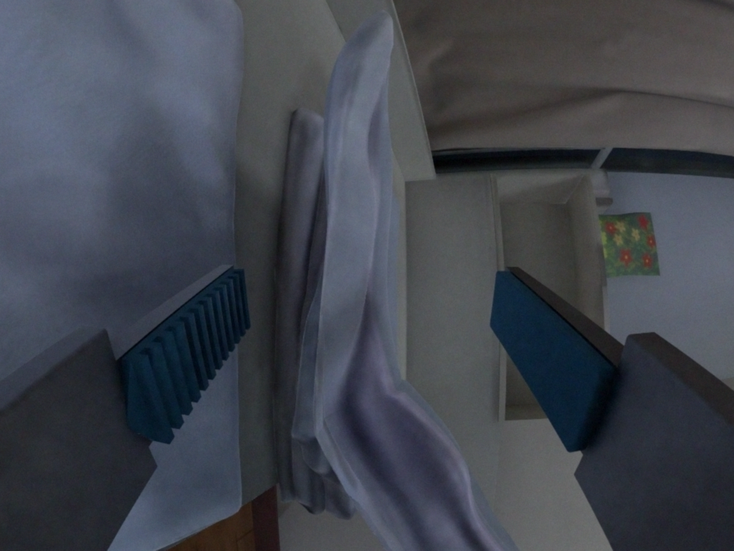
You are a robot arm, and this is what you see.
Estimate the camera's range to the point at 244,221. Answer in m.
approx. 0.254 metres
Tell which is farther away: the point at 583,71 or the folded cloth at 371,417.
the point at 583,71
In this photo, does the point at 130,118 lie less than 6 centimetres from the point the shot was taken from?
no
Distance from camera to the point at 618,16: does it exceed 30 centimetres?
yes
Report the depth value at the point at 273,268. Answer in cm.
approx. 29.4 centimetres
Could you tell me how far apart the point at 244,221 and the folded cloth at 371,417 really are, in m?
approx. 0.203 metres
